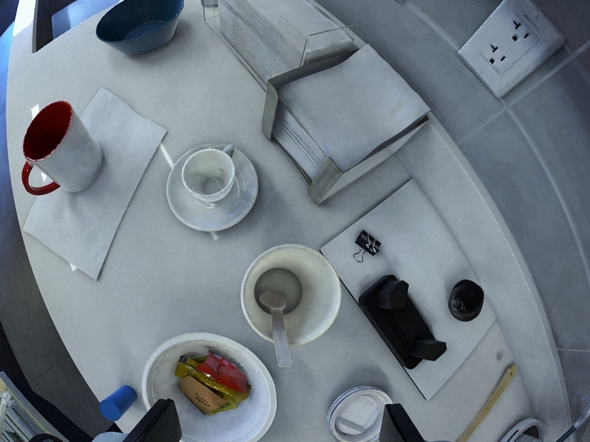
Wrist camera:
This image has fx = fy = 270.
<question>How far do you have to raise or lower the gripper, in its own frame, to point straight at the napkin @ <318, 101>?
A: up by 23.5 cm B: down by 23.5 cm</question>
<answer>A</answer>
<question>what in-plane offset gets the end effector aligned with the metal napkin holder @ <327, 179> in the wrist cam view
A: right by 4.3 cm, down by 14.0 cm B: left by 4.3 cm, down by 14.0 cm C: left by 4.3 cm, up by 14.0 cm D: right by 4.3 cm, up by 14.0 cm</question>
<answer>D</answer>
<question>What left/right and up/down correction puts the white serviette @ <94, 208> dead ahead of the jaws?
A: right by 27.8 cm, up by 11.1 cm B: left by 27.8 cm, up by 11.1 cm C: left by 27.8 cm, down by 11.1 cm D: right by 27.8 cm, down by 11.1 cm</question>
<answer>B</answer>
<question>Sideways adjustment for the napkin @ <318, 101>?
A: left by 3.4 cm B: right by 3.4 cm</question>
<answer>B</answer>
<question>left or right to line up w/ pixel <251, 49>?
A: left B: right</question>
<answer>A</answer>
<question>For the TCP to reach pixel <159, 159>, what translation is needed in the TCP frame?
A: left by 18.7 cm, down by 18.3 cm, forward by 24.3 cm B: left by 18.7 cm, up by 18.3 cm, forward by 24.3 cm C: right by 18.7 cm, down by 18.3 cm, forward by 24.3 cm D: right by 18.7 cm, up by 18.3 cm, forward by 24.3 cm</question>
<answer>B</answer>
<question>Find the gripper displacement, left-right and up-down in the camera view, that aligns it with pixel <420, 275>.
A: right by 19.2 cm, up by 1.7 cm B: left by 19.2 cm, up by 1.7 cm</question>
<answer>A</answer>
